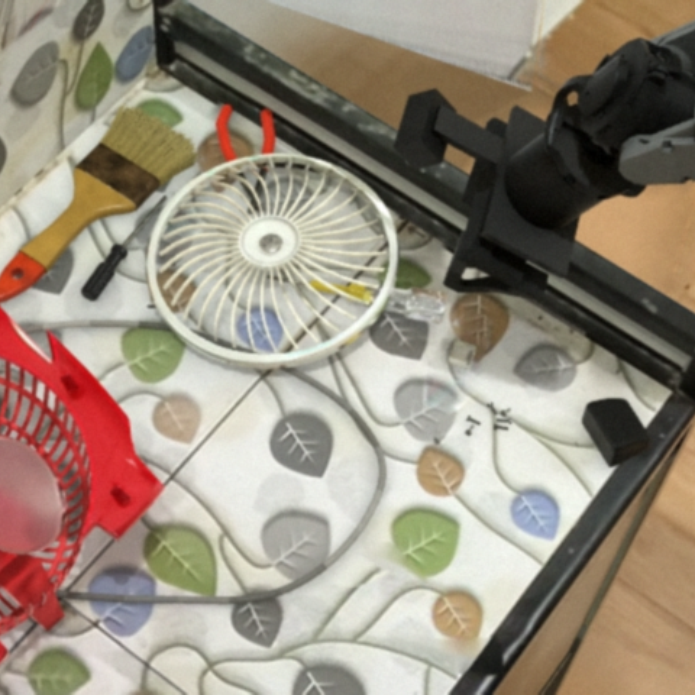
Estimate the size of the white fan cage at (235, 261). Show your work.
Real size ≈ 19.3 cm
Opposite edges: (144, 261), (399, 261)
Size in pixels = 399 - 144 = 255 px
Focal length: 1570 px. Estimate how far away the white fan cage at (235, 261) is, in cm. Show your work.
Depth = focal length * real size / size in pixels = 1570 * 19.3 / 255 = 118.8 cm
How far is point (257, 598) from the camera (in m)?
1.068
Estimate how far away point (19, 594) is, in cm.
100.8
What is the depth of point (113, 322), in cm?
117.3
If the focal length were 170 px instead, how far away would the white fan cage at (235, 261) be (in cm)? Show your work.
Depth = focal length * real size / size in pixels = 170 * 19.3 / 255 = 12.9 cm
